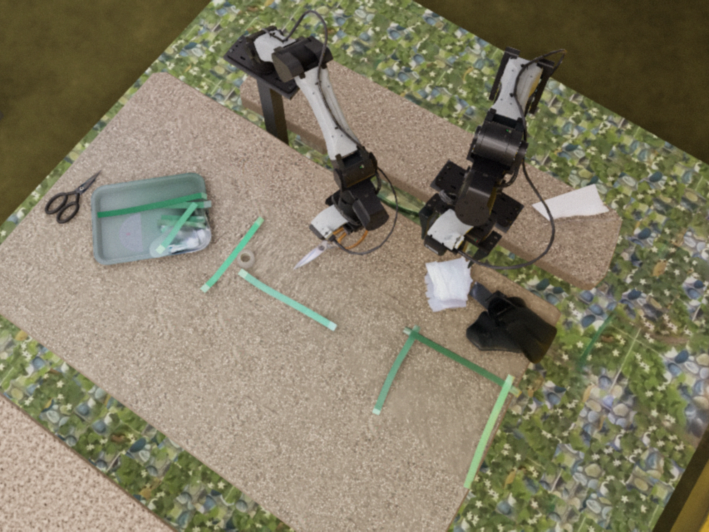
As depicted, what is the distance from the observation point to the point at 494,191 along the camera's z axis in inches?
47.56

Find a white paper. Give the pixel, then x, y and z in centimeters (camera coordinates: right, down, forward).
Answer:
(583, 201), at (63.4, -17.9, 206.8)

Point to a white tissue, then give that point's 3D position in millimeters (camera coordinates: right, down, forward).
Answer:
(440,283), at (203, 40, 1744)

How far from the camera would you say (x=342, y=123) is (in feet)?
4.84

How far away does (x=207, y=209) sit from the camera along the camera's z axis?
5.904ft

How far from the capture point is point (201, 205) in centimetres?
180.5

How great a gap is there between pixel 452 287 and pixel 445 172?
0.887ft

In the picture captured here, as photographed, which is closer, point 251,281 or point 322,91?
point 322,91

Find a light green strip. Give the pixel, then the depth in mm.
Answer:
[276,293], 1747 mm

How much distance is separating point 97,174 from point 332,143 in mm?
700

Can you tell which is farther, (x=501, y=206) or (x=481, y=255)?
(x=501, y=206)

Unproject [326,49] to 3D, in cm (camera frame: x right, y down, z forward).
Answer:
(-5.5, -42.1, 144.6)

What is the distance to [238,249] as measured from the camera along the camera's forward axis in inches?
70.26

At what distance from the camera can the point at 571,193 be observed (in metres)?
2.10

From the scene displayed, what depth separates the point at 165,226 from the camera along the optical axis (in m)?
1.80

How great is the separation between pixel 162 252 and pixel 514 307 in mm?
831

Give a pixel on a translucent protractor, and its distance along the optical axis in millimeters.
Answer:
(128,229), 1797 millimeters

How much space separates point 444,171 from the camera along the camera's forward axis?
1.75 metres

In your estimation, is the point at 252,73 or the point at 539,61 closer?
the point at 539,61

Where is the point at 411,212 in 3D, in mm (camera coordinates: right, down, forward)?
(189, -180, 2494)

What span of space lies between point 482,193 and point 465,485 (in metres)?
0.74
